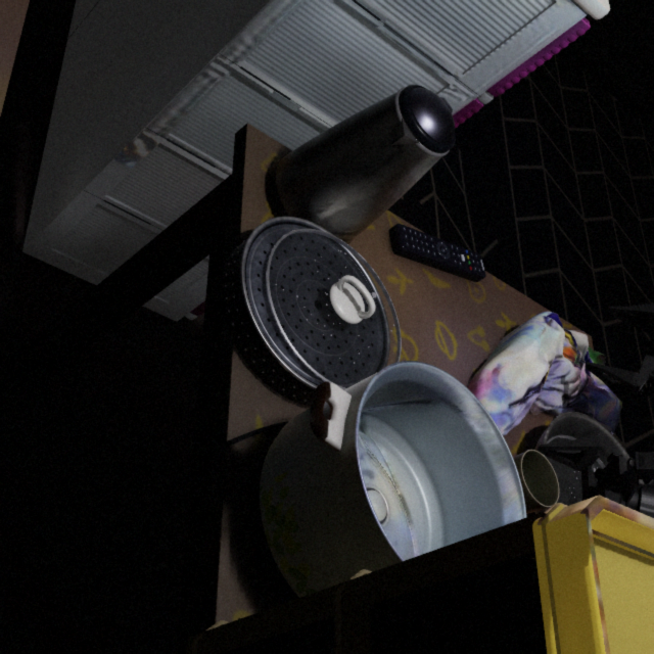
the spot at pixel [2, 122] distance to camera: 7 ft.
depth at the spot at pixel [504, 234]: 10 ft.
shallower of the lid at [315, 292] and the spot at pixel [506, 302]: The lid at [315, 292].
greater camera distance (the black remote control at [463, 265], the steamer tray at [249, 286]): The black remote control.
